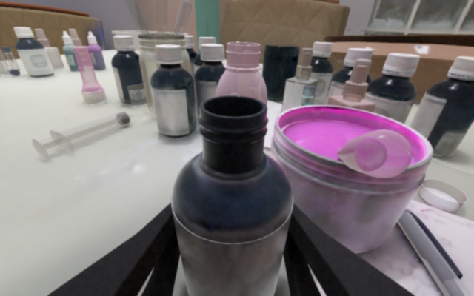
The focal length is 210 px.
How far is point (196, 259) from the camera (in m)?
0.077
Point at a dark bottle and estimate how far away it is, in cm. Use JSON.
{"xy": [238, 232], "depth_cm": 6.7}
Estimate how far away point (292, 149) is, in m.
0.121
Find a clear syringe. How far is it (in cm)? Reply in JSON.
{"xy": [46, 144], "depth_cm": 21.3}
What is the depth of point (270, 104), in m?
0.376
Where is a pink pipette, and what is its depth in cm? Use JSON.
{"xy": [380, 154], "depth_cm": 5.7}
